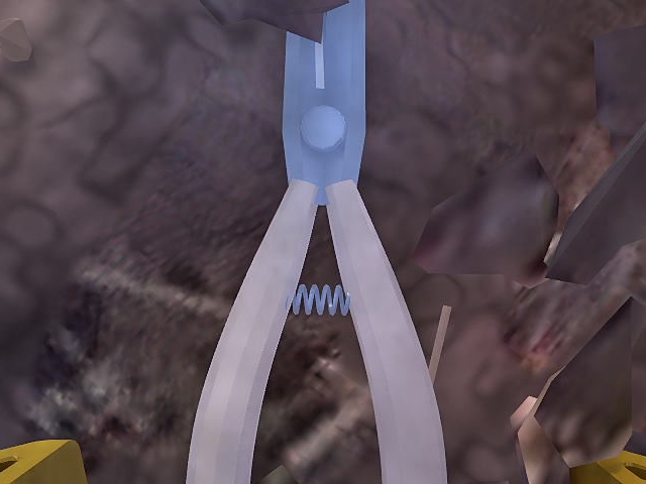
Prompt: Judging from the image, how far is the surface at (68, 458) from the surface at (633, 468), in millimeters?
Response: 86 millimeters

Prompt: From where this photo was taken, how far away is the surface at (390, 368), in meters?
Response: 0.099 meters

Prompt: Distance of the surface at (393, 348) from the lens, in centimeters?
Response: 9.9 centimeters

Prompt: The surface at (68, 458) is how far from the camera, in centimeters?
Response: 8.8 centimeters

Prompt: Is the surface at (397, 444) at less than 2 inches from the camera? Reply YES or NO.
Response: NO

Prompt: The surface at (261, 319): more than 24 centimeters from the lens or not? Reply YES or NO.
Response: NO

